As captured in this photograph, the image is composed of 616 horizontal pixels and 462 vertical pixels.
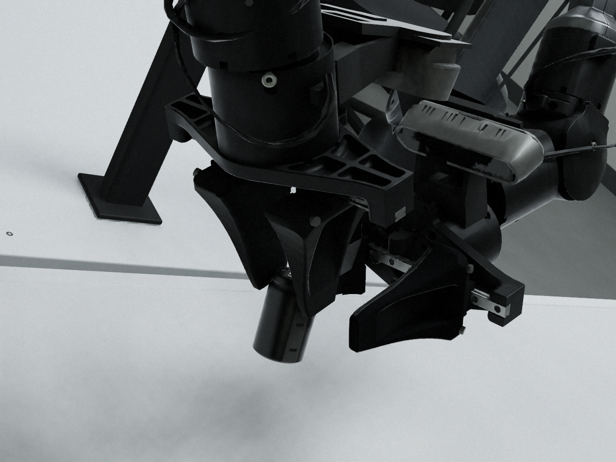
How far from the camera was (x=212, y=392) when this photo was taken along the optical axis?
66.0 cm

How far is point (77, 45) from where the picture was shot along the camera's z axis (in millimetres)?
1043

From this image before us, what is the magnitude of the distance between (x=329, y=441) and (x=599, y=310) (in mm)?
516

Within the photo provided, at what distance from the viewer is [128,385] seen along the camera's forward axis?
62.7cm

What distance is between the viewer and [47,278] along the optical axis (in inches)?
26.72

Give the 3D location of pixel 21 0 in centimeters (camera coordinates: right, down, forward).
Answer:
(-32.0, -25.8, 107.6)

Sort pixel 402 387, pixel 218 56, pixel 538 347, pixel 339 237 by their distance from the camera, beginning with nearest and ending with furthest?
pixel 218 56
pixel 339 237
pixel 402 387
pixel 538 347

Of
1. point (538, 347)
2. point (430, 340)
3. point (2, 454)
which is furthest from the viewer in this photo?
point (538, 347)

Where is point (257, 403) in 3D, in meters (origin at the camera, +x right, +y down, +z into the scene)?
(-0.035, 0.120, 0.672)

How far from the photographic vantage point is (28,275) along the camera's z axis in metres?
0.67

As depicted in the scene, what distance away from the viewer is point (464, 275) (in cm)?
52.7

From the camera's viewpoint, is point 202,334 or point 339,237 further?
point 202,334

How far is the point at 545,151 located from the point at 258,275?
9.00 inches

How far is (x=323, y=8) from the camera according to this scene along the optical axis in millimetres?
488

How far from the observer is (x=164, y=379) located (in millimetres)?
648

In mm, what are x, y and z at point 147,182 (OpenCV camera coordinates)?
(-135, -41, 807)

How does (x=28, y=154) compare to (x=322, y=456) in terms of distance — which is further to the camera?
(x=28, y=154)

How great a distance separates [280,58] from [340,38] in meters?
0.10

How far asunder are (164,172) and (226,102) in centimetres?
49.2

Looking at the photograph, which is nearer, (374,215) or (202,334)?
(374,215)

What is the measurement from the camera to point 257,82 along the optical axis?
1.332ft

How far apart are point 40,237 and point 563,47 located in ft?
1.33

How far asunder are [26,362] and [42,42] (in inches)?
19.96
